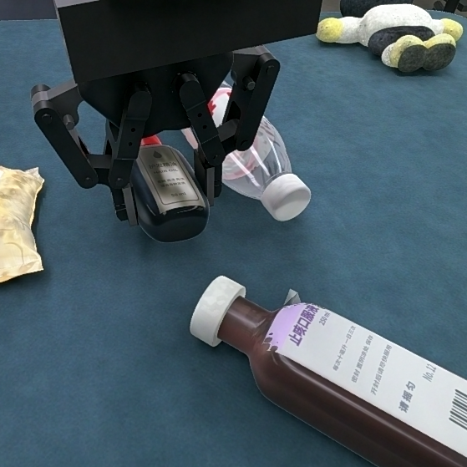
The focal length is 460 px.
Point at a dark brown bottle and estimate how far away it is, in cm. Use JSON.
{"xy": [401, 400], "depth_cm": 22.5}
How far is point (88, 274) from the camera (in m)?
0.331
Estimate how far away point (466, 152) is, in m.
0.442
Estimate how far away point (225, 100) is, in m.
0.380
